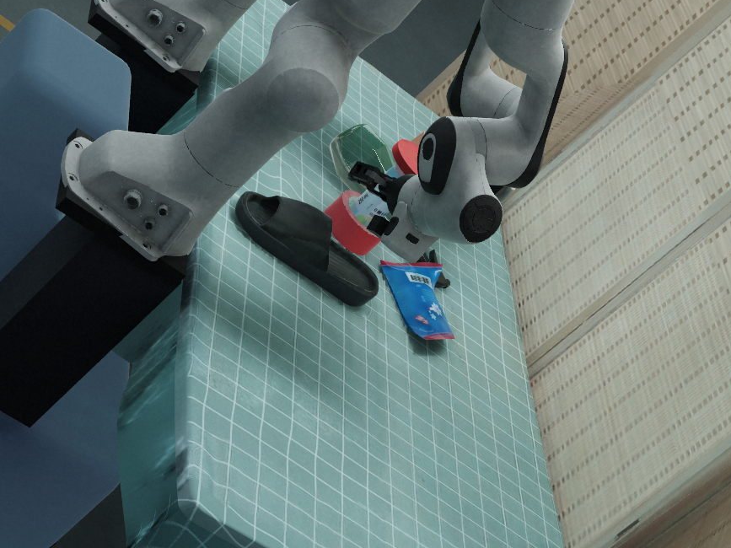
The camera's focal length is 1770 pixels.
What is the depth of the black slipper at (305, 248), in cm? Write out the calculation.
Physical size ≈ 10.1 cm
Opposite edges: (293, 268), (328, 215)
Size in the image = √((328 − 293)² + (268 − 215)²) = 64 px
Depth = focal length × physical size / size in the image = 1770 × 10.1 / 64 = 279.3 cm
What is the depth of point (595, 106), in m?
3.447
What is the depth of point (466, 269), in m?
3.180
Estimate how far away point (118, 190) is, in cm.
237.4
